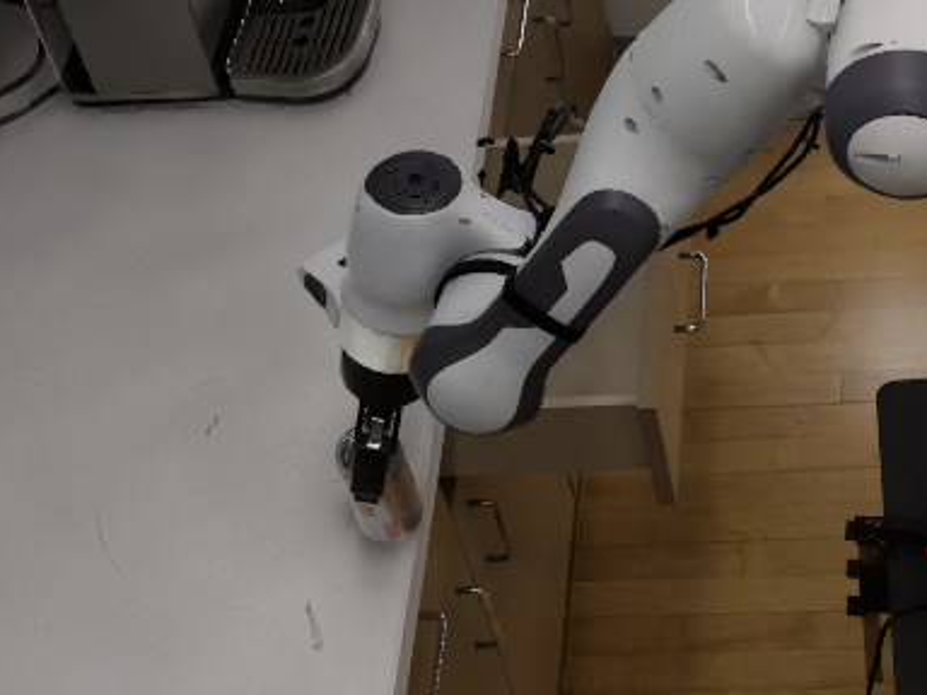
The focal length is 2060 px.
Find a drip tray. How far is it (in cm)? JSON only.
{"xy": [329, 56], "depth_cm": 219.3}
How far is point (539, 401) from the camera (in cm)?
146.7
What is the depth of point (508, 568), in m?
2.324
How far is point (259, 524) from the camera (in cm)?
183.8
